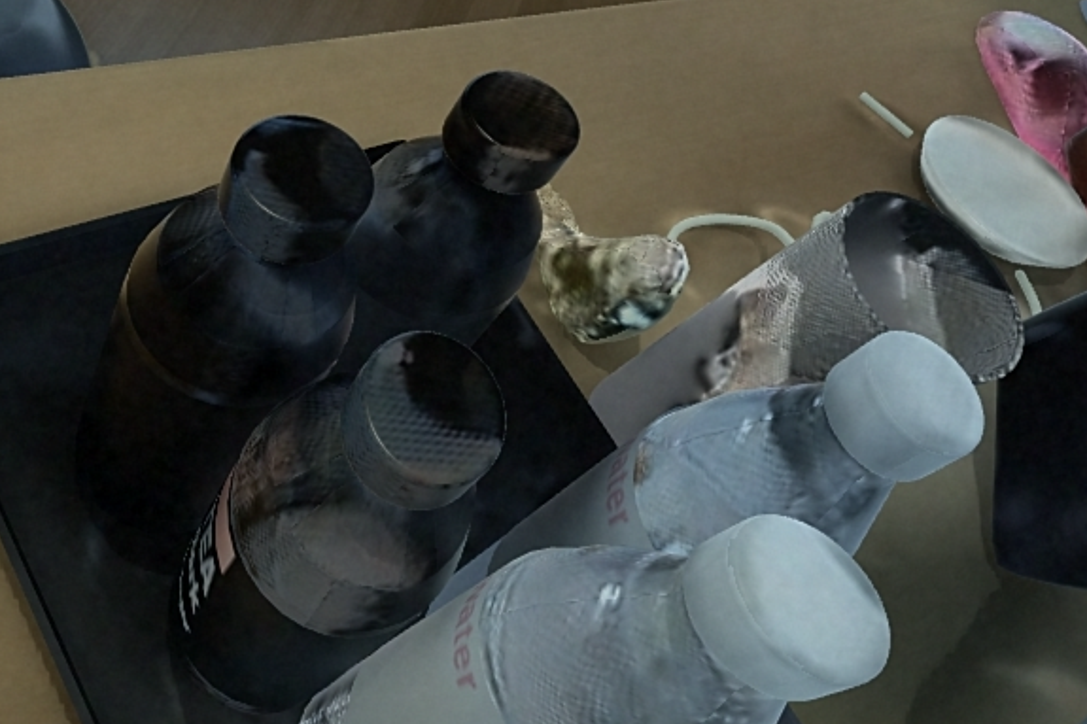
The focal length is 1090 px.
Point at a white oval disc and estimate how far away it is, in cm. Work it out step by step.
Location: (953, 167)
Edge pixels: (928, 129), (1082, 262)
Size in pixels = √((1082 − 928)² + (262 − 129)²) = 203 px
True size ≈ 12.4 cm
Depth = focal length × true size ÷ size in pixels = 1090 × 12.4 ÷ 203 = 66.6 cm
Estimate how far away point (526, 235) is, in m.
0.344
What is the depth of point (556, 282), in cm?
51.9
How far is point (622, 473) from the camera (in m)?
0.303
